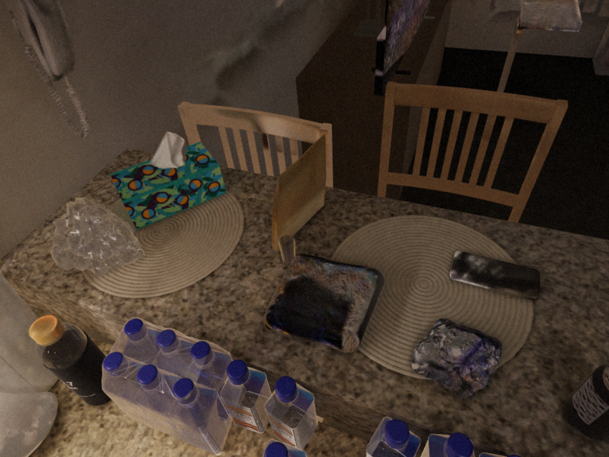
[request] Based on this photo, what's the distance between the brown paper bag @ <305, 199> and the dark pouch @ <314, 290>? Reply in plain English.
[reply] About 8.2 inches apart.
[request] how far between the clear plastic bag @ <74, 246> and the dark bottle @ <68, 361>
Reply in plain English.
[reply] Approximately 9.2 inches.
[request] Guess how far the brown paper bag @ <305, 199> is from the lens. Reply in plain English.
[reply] It's about 32.8 inches away.
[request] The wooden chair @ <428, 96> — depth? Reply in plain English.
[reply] The wooden chair @ <428, 96> sits about 43.9 inches away.
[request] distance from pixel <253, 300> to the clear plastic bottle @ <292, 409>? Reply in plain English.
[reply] It comes to 8.8 inches.
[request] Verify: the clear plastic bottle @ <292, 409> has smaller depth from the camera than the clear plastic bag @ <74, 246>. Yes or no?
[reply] Yes
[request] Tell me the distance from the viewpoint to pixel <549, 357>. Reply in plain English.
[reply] About 25.4 inches.
